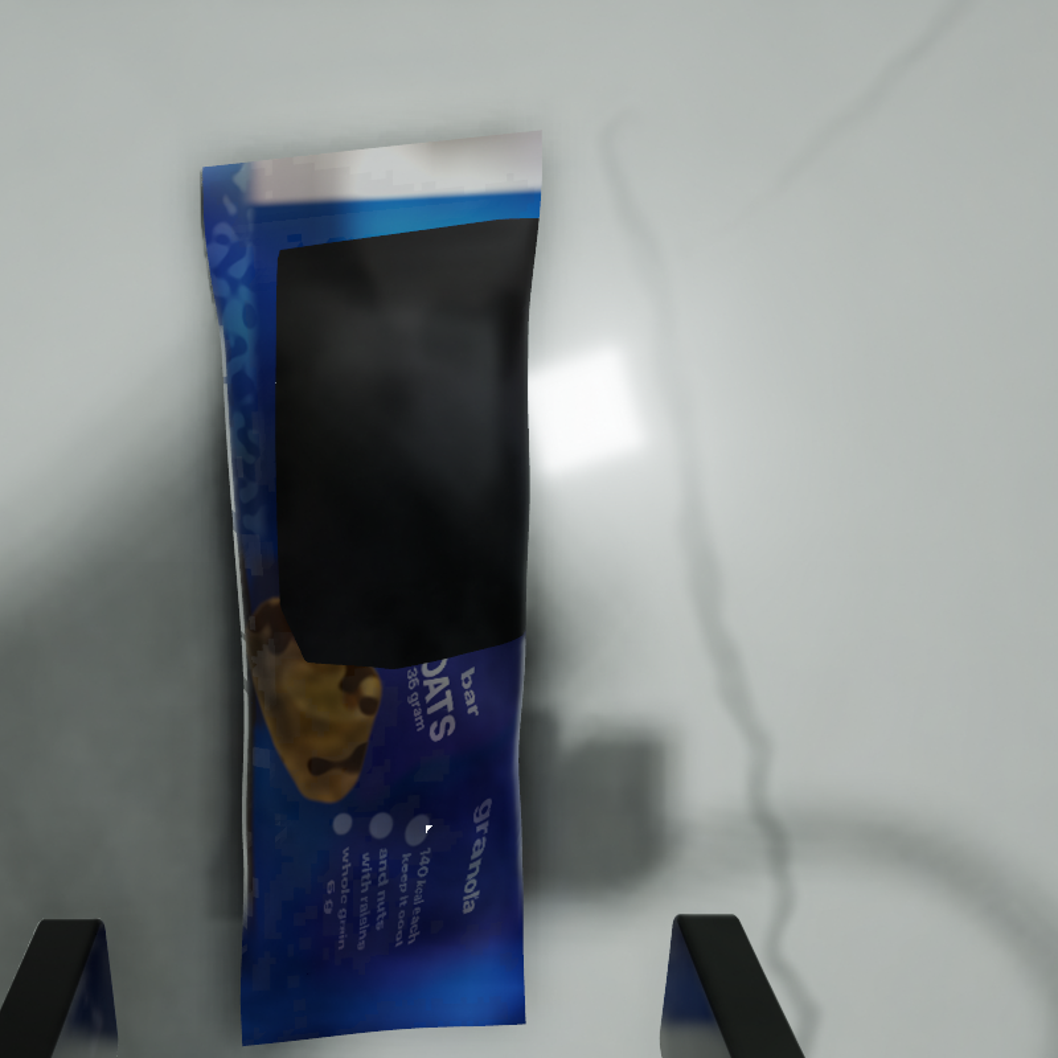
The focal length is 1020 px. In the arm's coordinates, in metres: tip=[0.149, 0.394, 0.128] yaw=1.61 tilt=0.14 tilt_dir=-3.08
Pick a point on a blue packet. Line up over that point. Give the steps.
Blue packet: at (344, 480)
Going straight down, the gripper lands at: (389, 811)
Error right in the picture ≈ -0.007 m
Error up in the picture ≈ 0.053 m
Picture right, in the arm's axes = (cos(yaw), sin(yaw)) = (cos(1.61), sin(1.61)) = (-0.039, 0.999)
Picture up, in the arm's axes = (-sin(yaw), cos(yaw)) = (-0.999, -0.039)
Move = error right · picture right + error up · picture up = -0.007 · (-0.039, 0.999) + 0.053 · (-0.999, -0.039) = (-0.053, -0.009) m
Target = tip + move = (0.149, 0.394) + (-0.053, -0.009) = (0.096, 0.385) m
Length of the move = √((-0.053)² + (-0.009)²) = 0.054 m
Lined up to begin with (within 0.02 m)? 0.054 ≥ 0.02, so no
